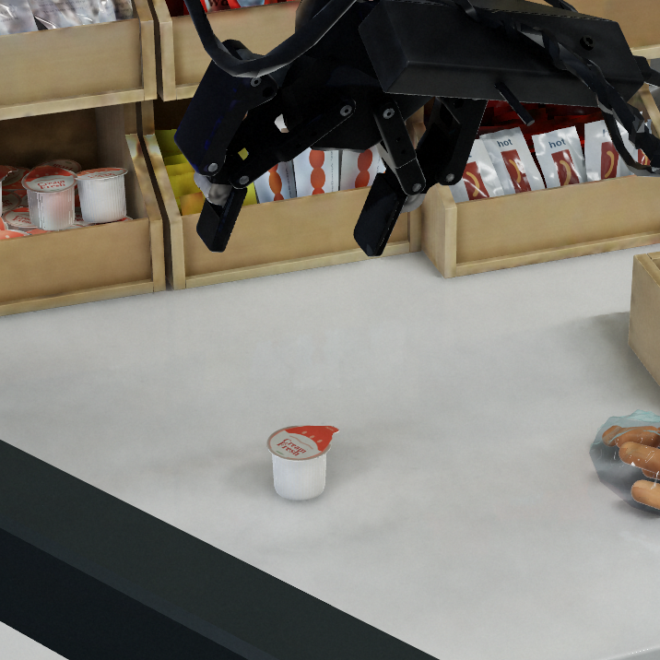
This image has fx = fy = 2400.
* **the creamer cup at <302, 458> range from camera:** 1.28 m
* **the hot sauce sachet at <506, 144> depth:** 1.53 m
* **the spot at pixel <95, 321> camera depth:** 1.46 m
* **the spot at pixel <472, 341> ↔ the hot sauce sachet at <506, 144> distance:** 0.15 m
